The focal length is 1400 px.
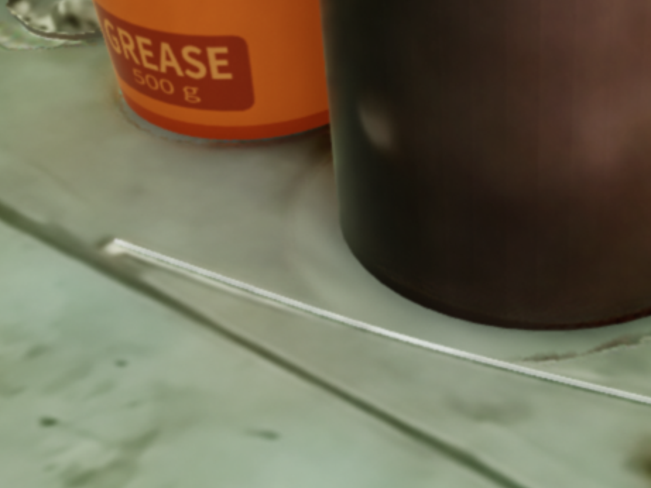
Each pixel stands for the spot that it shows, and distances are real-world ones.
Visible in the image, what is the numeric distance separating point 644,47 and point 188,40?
161 mm

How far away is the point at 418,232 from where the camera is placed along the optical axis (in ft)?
1.186

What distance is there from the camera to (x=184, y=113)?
1.474 ft

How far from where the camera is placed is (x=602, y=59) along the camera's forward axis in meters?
0.316

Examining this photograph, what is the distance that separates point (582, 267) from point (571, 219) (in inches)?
0.62

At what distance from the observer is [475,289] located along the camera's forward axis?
1.188 feet

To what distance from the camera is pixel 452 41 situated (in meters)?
0.321

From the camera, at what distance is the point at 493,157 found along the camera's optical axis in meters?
0.335

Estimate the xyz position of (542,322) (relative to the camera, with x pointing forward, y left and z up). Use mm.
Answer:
(363, -57, -20)

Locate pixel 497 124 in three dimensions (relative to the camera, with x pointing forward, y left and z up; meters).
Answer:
(0.330, -0.041, 0.028)

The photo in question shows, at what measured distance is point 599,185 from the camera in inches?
13.24

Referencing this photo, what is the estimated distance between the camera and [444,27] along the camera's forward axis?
320mm

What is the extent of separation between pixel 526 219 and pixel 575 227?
0.012m

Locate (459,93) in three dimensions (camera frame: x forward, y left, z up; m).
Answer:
(0.329, -0.032, 0.035)

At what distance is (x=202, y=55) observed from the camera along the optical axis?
430 mm
